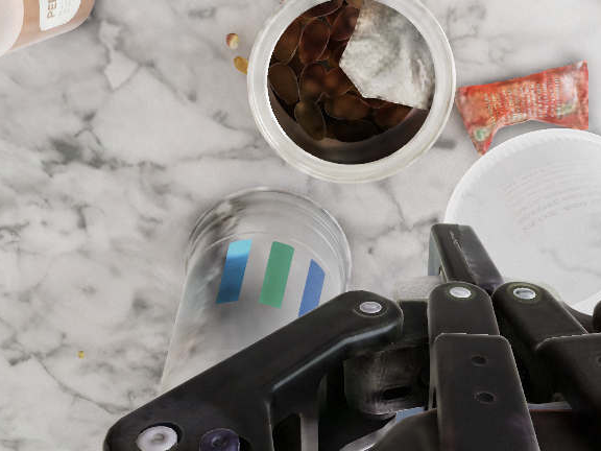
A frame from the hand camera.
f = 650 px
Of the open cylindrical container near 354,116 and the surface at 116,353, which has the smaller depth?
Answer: The open cylindrical container near 354,116.
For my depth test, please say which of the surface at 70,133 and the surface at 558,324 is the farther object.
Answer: The surface at 70,133.
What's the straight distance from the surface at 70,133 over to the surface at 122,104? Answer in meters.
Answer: Around 0.033m.
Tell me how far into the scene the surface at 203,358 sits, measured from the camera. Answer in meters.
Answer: Around 0.255m.
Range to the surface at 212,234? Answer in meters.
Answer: Around 0.340m.
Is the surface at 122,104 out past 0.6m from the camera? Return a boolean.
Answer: False
